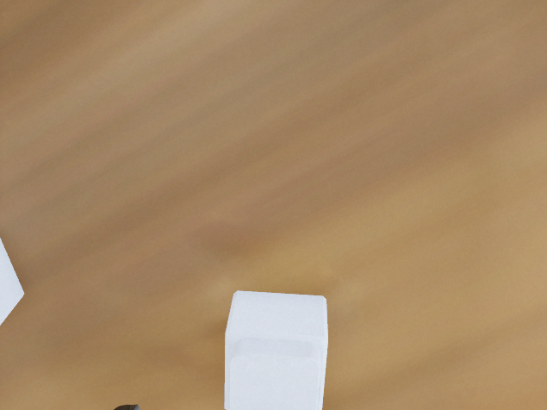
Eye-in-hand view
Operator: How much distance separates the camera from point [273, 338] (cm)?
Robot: about 12.5 cm
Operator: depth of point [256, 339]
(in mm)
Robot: about 125 mm
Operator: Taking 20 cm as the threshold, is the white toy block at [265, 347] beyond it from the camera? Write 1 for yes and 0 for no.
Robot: 0
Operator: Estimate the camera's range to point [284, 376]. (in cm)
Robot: about 12.2 cm
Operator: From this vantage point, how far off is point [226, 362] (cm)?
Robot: about 12.8 cm
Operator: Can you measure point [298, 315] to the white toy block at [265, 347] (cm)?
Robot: about 1.1 cm
